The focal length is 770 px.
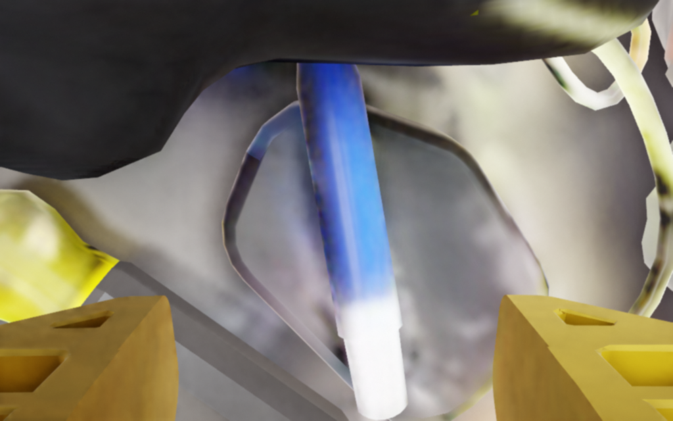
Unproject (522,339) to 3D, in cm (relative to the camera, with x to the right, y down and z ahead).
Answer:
(1.9, 1.3, 7.9)

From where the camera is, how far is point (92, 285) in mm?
141

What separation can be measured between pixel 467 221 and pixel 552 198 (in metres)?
0.027

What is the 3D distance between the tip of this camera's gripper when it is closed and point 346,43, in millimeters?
35

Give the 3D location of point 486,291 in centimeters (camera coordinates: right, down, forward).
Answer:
(2.7, 1.5, 14.0)

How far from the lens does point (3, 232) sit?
0.450 ft

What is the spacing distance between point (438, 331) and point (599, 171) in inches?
1.84

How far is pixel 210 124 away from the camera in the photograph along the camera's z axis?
6.02 inches

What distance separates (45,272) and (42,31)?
0.181 feet

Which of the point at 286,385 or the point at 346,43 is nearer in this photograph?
the point at 346,43

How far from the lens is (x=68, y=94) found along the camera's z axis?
3.93 inches

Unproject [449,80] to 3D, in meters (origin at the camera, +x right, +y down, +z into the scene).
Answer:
(0.022, -0.025, 0.151)

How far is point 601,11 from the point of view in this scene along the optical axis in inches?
3.17

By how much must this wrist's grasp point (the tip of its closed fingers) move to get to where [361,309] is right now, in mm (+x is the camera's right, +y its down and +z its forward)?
(4, 3, 37)

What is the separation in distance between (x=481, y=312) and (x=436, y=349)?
1.1cm

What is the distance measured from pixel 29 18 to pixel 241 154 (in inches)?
2.40

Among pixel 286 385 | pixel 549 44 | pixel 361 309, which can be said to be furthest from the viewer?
pixel 286 385

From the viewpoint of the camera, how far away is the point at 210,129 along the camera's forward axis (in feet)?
0.502

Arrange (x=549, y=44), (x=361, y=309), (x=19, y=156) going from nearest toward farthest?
(x=549, y=44) < (x=19, y=156) < (x=361, y=309)

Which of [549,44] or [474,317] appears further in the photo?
[474,317]

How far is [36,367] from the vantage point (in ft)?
0.224

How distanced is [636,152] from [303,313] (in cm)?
7.3

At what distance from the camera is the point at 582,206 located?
0.155m

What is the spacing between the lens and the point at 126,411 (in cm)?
7.0

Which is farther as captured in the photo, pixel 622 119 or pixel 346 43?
pixel 622 119

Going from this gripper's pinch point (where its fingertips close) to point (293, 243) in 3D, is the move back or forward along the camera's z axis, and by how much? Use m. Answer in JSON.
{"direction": "forward", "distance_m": 0.046}

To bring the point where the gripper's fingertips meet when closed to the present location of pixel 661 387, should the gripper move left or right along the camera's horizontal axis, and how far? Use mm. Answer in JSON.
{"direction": "right", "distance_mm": 25}
